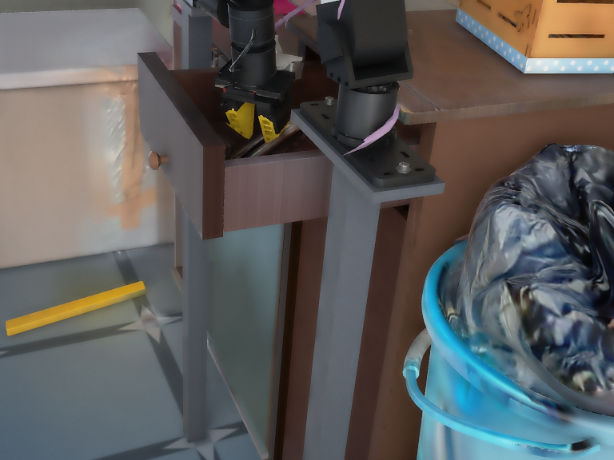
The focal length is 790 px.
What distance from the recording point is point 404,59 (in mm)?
819

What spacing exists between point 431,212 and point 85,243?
163.1 cm

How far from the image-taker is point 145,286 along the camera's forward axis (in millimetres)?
2360

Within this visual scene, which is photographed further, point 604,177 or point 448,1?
point 448,1

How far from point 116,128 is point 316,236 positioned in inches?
44.02

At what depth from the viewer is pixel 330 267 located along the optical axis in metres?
0.930

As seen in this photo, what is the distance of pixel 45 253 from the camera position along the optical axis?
2.401 meters

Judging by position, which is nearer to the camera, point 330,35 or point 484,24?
point 330,35

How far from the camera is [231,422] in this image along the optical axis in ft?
6.266

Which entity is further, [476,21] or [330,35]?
[476,21]

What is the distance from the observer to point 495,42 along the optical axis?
1165mm

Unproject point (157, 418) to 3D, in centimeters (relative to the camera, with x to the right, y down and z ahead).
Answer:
(-36.0, 45.2, 190.5)

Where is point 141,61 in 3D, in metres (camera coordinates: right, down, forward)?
(-0.236, -0.240, 1.130)

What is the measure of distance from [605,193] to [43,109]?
1.640 metres

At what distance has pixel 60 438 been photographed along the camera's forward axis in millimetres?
1827

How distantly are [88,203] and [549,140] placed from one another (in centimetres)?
163.6

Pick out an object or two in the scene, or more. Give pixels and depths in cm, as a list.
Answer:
- yellow bar (106, 299): 225.2 cm

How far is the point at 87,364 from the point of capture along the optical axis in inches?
80.61
